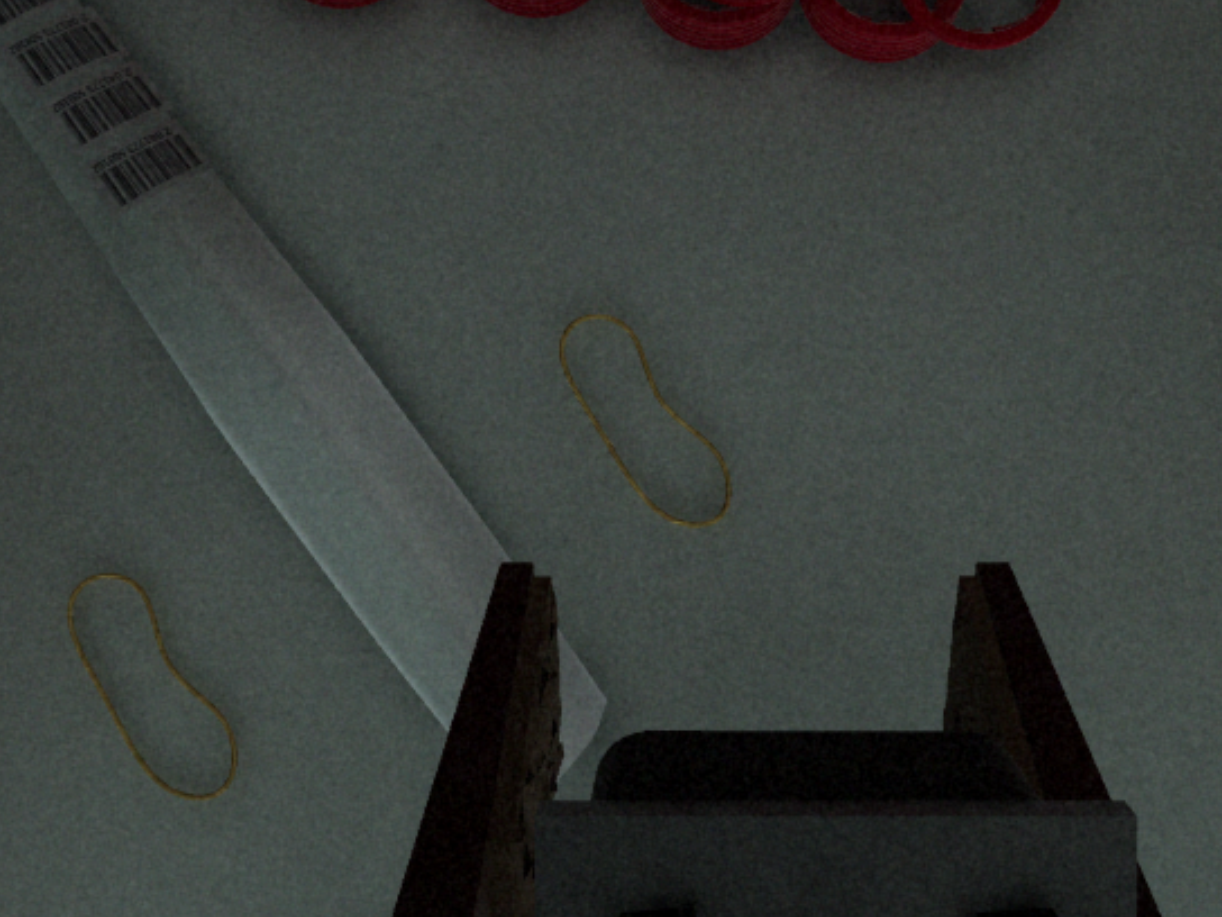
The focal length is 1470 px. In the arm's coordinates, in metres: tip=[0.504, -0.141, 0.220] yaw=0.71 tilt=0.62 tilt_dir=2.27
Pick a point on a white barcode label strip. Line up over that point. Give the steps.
White barcode label strip: pixel (423, 583)
Spot straight below the gripper: (718, 610)
Gap right in the image ≈ -0.066 m
Gap up in the image ≈ 0.006 m
Image right, in the arm's axes = (cos(yaw), sin(yaw)) = (cos(0.71), sin(0.71)) = (0.758, 0.652)
Image up, in the arm's axes = (-sin(yaw), cos(yaw)) = (-0.652, 0.758)
Move = gap right × image right + gap up × image up = -0.066 × (0.758, 0.652) + 0.006 × (-0.652, 0.758) = (-0.054, -0.038) m
Target = tip + move = (0.504, -0.141) + (-0.054, -0.038) = (0.450, -0.179) m
Distance to move = √((-0.054)² + (-0.038)²) = 0.066 m
Lined up before moving (within 0.02 m)? 0.066 ≥ 0.02, so no
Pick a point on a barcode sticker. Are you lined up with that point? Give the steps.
Barcode sticker: pixel (70, 113)
Spot straight below the gripper: (718, 610)
Gap right in the image ≈ -0.151 m
Gap up in the image ≈ 0.114 m
Image right, in the arm's axes = (cos(yaw), sin(yaw)) = (cos(0.71), sin(0.71)) = (0.758, 0.652)
Image up, in the arm's axes = (-sin(yaw), cos(yaw)) = (-0.652, 0.758)
Move = gap right × image right + gap up × image up = -0.151 × (0.758, 0.652) + 0.114 × (-0.652, 0.758) = (-0.189, -0.012) m
Target = tip + move = (0.504, -0.141) + (-0.189, -0.012) = (0.315, -0.153) m
Distance to move = √((-0.189)² + (-0.012)²) = 0.189 m
Lined up (within 0.02 m)? 0.189 ≥ 0.02, so no
